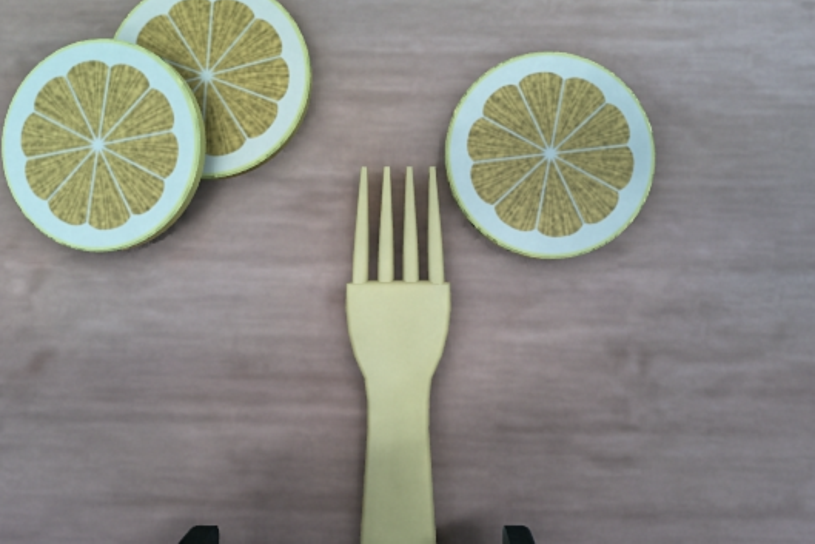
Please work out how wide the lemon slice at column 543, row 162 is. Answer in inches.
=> 2.3 in
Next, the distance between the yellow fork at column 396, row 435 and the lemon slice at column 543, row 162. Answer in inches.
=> 3.3 in
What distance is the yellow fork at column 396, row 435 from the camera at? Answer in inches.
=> 5.9 in
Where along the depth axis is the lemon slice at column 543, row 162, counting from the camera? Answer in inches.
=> 6.2 in
